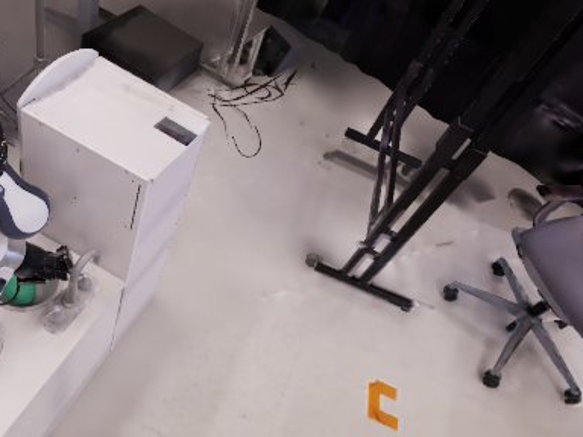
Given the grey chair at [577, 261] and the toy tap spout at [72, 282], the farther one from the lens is the grey chair.
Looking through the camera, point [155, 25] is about 2.39 m away.
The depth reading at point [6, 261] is 0.92 m.
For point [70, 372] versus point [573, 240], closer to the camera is point [70, 372].
